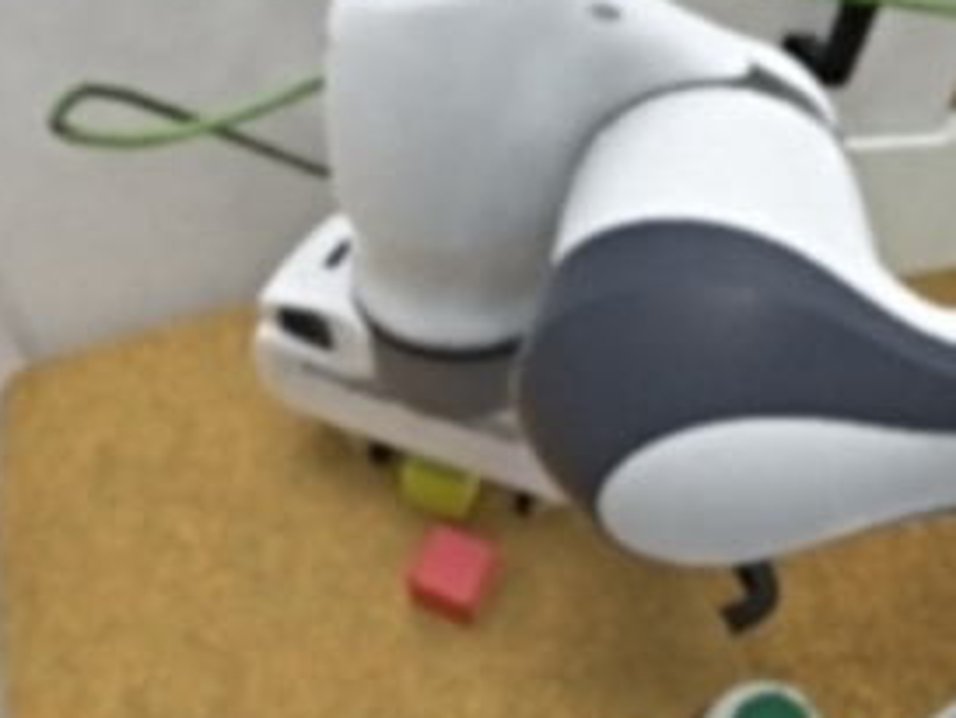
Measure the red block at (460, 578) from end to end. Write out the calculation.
Real size ≈ 3.9 cm
Endpoints: (416, 558), (488, 591)
Size in pixels = √((488 − 416)² + (591 − 558)²) = 79 px
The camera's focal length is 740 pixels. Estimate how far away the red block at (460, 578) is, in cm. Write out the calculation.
Depth = focal length × real size / size in pixels = 740 × 3.9 / 79 = 36.5 cm
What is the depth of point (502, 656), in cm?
36.8
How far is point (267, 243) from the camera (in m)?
0.47
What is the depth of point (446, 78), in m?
0.18
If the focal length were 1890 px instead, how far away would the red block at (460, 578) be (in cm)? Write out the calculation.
Depth = focal length × real size / size in pixels = 1890 × 3.9 / 79 = 93.3 cm
